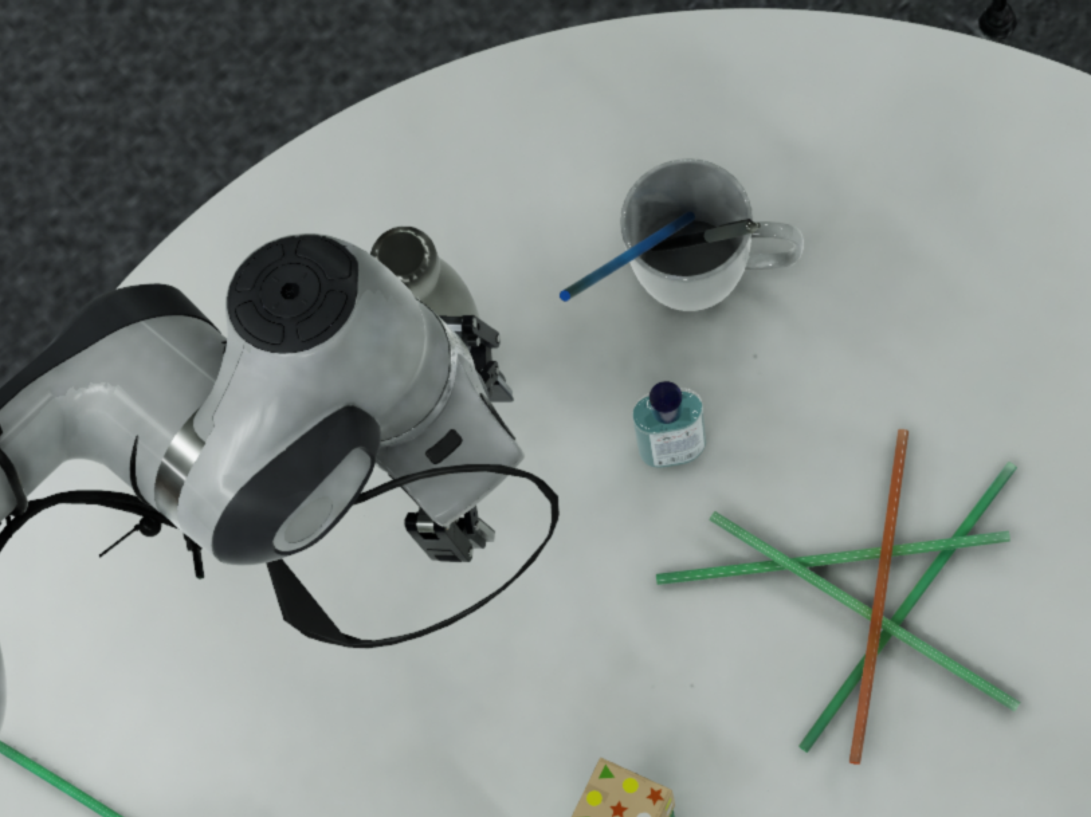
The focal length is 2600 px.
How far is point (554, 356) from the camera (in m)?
1.926
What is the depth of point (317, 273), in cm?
133.3
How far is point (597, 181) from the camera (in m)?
1.958
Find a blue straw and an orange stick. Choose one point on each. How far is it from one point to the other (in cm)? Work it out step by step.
Blue straw: at (652, 240), depth: about 184.4 cm
Orange stick: at (902, 444), depth: about 185.0 cm
Gap across the image: about 23.0 cm
Depth gap = 185.0 - 184.4 = 0.6 cm
Total distance = sqrt(gap across the image^2 + depth gap^2) = sqrt(23.0^2 + 0.6^2) = 23.0 cm
